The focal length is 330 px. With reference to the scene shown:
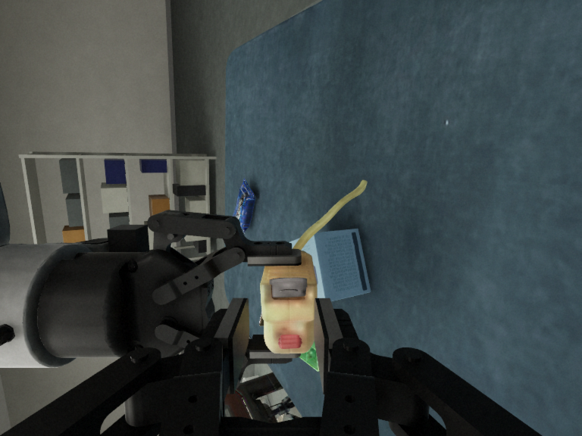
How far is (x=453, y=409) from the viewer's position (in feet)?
0.26

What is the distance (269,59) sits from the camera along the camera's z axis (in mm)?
635

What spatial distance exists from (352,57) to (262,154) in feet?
1.05

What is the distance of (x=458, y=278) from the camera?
0.31m

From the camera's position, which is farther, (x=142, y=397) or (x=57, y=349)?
(x=57, y=349)

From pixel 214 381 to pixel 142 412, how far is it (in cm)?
3.4

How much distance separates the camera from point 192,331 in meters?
0.23

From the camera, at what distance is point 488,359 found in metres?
0.29

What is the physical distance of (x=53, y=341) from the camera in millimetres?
208

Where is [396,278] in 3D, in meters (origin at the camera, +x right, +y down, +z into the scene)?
(0.124, 0.072, 0.383)

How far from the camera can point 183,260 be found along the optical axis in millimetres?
242

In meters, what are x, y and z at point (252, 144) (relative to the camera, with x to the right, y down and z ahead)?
(-0.087, -0.169, 0.744)

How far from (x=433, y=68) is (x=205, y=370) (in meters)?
0.34

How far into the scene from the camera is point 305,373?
605 millimetres

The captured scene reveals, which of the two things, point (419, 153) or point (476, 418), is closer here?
point (476, 418)

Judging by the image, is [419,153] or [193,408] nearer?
[193,408]

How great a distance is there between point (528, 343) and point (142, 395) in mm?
290

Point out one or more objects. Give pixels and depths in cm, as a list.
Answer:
- blue snack packet [241,208]: 75.5 cm
- yellow tape measure [297,297]: 19.5 cm
